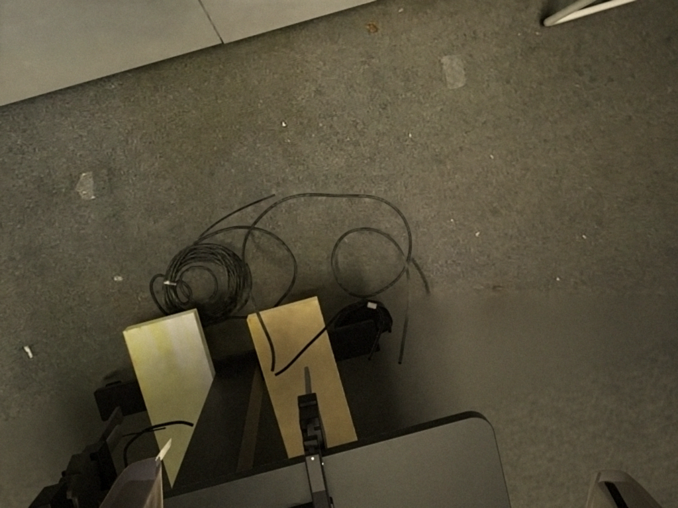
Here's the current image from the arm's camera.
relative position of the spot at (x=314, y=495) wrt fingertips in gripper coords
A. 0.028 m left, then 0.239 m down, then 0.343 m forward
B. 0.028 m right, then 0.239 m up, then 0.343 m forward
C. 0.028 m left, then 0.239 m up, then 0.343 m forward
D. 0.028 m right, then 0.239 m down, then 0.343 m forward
A

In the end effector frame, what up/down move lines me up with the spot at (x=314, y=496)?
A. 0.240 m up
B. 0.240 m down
B

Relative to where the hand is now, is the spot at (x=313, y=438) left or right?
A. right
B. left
B

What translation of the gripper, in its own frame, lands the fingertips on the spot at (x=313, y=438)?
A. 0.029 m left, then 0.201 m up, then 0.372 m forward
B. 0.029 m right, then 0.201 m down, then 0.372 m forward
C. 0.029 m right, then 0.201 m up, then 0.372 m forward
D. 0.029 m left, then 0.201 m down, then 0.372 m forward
D

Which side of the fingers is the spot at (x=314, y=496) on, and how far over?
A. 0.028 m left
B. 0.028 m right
A

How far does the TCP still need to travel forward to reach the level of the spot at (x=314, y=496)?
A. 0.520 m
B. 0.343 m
B

